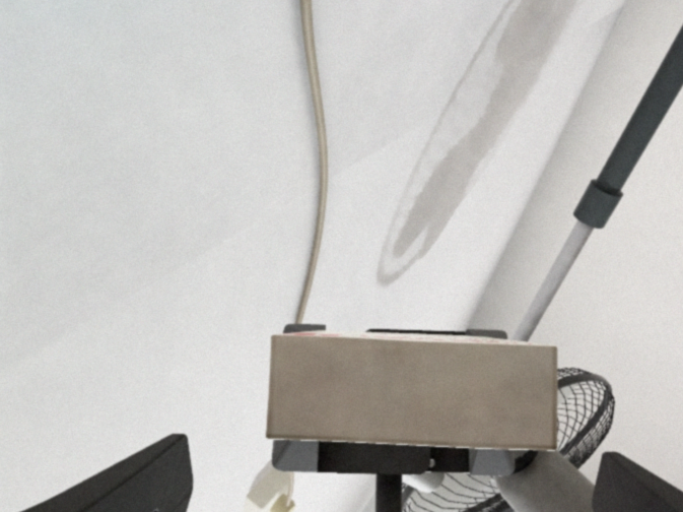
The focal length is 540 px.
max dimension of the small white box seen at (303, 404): 6.5 cm.
